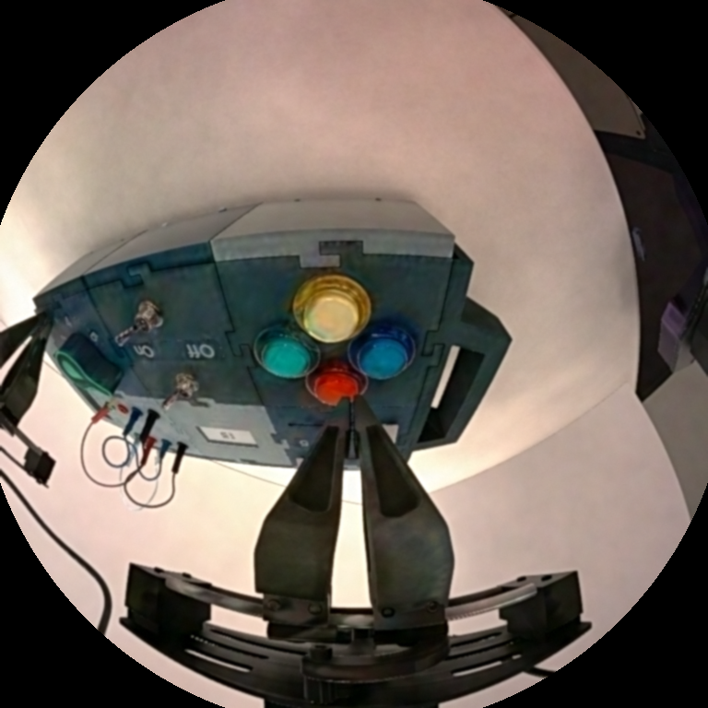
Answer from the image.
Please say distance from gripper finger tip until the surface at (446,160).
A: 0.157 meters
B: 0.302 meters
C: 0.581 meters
A
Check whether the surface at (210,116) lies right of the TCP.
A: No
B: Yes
A
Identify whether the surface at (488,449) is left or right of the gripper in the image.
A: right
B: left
A
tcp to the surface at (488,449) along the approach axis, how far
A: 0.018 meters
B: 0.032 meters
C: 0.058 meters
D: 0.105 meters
D
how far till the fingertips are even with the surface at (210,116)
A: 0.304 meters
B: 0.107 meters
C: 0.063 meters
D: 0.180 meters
B
